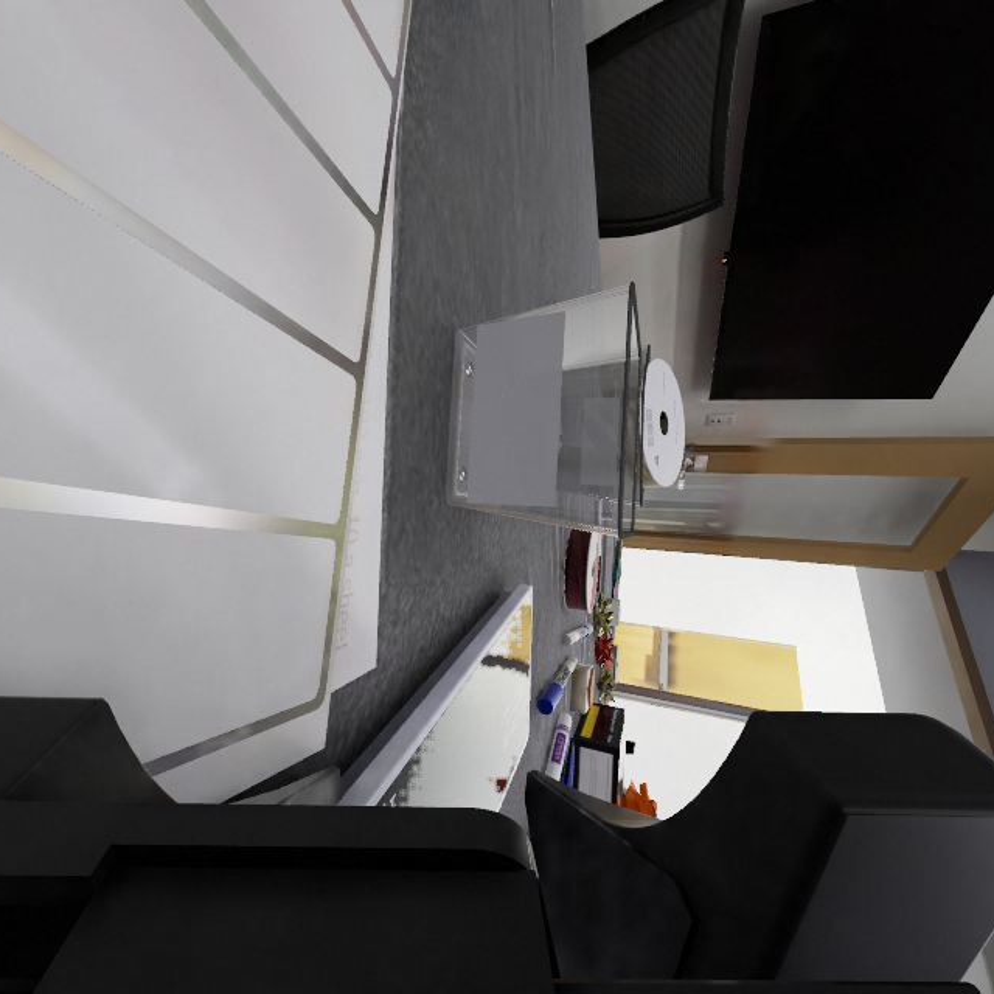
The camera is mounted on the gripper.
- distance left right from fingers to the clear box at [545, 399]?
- 4.4 cm right
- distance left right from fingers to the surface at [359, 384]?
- 2.4 cm left
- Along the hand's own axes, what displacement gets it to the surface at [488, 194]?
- 2.7 cm right, 19.2 cm up, 19.6 cm forward
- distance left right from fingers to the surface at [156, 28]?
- 4.9 cm left
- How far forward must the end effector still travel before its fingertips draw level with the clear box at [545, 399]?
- About 9.2 cm
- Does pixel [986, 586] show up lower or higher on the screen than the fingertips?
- Higher
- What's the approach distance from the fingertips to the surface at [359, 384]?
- About 5.1 cm
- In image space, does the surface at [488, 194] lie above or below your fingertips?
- Above
